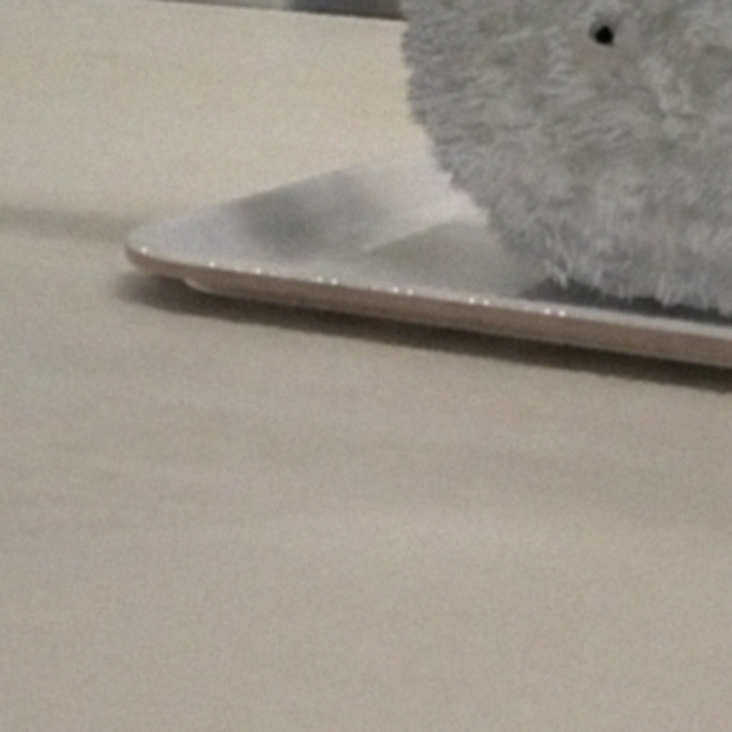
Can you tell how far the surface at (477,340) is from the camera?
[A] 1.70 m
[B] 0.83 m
B
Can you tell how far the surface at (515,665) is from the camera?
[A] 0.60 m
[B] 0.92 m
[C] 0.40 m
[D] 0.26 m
A
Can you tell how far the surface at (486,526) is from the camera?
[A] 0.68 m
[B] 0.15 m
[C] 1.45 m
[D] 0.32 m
A
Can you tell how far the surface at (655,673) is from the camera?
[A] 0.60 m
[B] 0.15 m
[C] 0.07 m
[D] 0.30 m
A
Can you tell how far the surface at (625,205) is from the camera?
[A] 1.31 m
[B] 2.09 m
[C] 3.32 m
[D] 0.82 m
D
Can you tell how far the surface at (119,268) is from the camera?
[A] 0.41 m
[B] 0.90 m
B
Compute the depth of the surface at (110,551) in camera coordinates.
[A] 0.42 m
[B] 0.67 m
B
